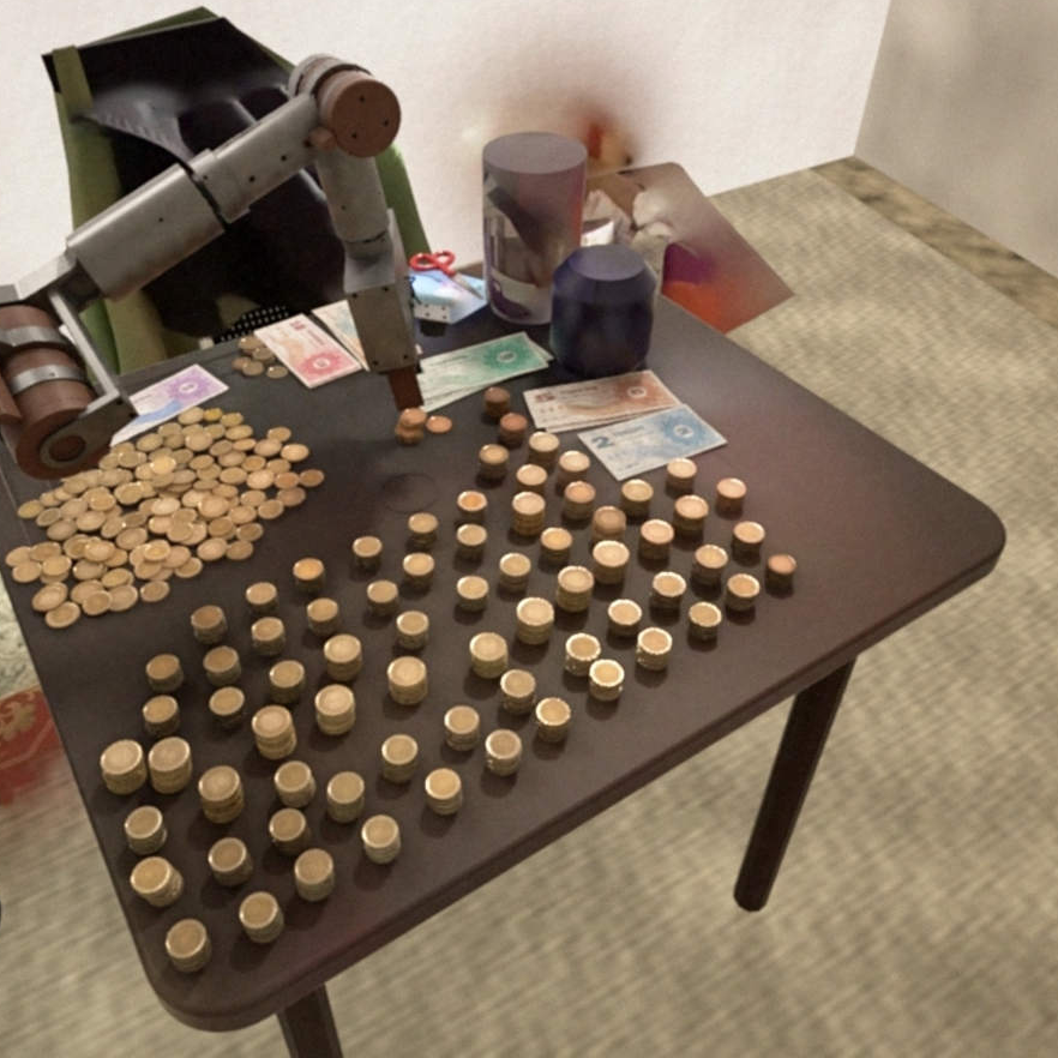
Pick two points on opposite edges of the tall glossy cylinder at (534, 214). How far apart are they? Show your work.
Actual size ≈ 21.5 cm
Opposite edges: (534, 131), (534, 323)
Apparent size = 323 - 131 = 192 px
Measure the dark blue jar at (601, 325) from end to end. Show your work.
Actual size ≈ 14.7 cm
Opposite edges: (596, 380), (609, 243)
Apparent size = sqrt((609 - 596)^2 + (380 - 243)^2) = 138 px
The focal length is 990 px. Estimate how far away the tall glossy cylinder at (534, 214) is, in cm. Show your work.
Depth = focal length * actual size / apparent size = 990 * 21.5 / 192 = 110.9 cm
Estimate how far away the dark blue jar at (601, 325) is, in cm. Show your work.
Depth = focal length * actual size / apparent size = 990 * 14.7 / 138 = 105.5 cm
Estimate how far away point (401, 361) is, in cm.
87.4
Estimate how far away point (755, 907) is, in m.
1.371
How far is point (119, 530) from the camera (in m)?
0.906
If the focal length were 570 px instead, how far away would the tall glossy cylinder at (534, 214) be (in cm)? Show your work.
Depth = focal length * actual size / apparent size = 570 * 21.5 / 192 = 63.8 cm
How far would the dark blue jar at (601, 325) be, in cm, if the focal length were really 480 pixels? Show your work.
Depth = focal length * actual size / apparent size = 480 * 14.7 / 138 = 51.1 cm
